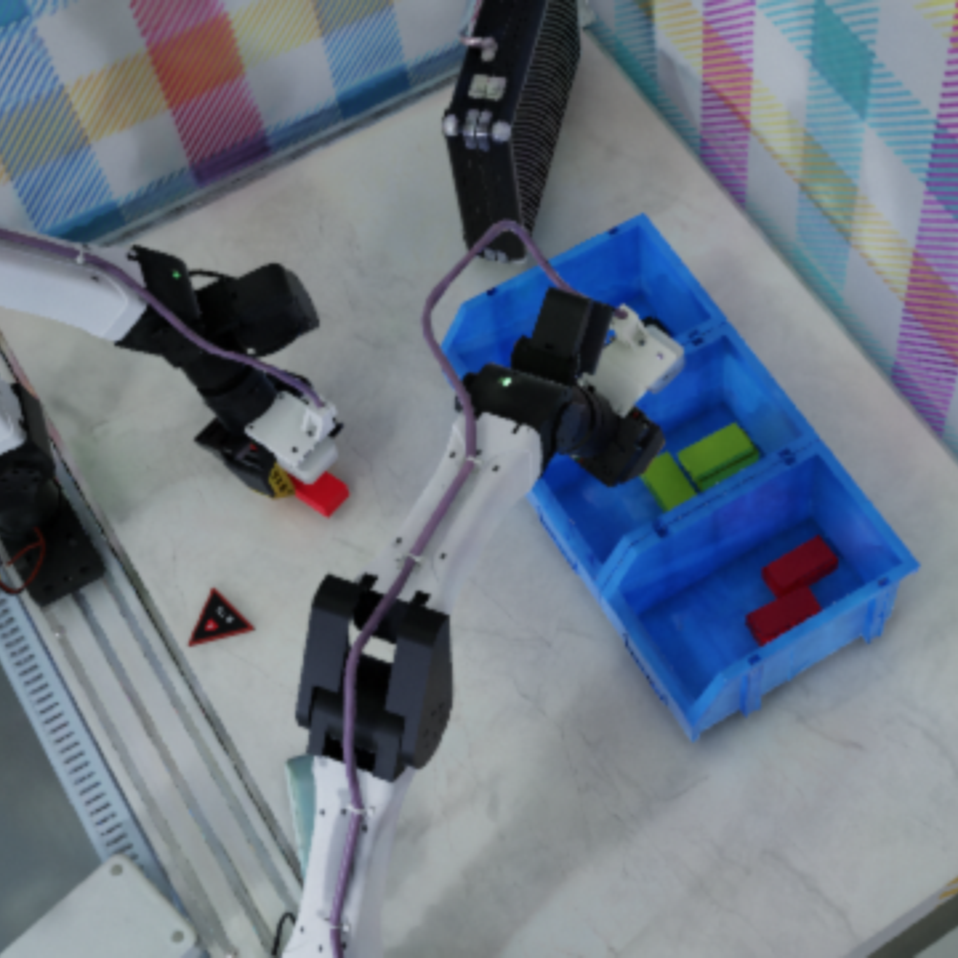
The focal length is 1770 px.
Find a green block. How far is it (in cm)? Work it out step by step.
Pixel: (703, 451)
Endpoints: (684, 467), (746, 436)
Size in pixels = √((746 - 684)² + (467 - 436)²) = 69 px
Physical size ≈ 6.7 cm
Depth = focal length × physical size / size in pixels = 1770 × 6.7 / 69 = 171.9 cm
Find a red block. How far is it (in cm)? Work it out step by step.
Pixel: (799, 570)
Endpoints: (769, 586), (830, 550)
Size in pixels = √((830 - 769)² + (586 - 550)²) = 71 px
Physical size ≈ 6.5 cm
Depth = focal length × physical size / size in pixels = 1770 × 6.5 / 71 = 162.0 cm
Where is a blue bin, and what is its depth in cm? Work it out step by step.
Pixel: (709, 557)
Endpoints: (636, 663), (880, 514)
Size in pixels = √((880 - 636)² + (663 - 514)²) = 286 px
Physical size ≈ 24.9 cm
Depth = focal length × physical size / size in pixels = 1770 × 24.9 / 286 = 154.1 cm
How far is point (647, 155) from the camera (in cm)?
188.8
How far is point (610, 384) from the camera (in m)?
1.472
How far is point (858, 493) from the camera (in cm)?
155.1
